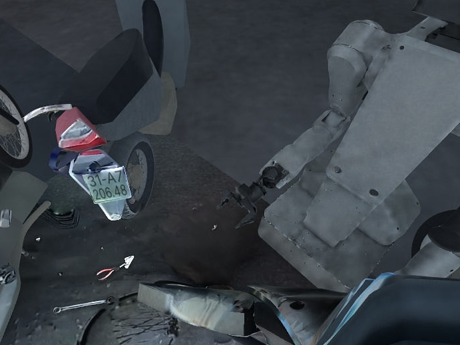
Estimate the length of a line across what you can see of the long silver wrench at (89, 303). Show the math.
Real span: about 26.5 cm
Endpoints: (54, 309), (109, 300)
Span in the image = sqrt((109 - 54)^2 + (309 - 300)^2) = 56 px
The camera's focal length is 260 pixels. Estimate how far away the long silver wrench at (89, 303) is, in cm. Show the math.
Distance from the camera = focal length * real span / span in the image = 260 * 26.5 / 56 = 123.0 cm
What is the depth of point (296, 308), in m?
0.484
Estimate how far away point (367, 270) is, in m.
1.097
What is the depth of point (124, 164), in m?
1.212
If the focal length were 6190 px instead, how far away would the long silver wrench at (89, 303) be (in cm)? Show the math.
Distance from the camera = focal length * real span / span in the image = 6190 * 26.5 / 56 = 2929.2 cm
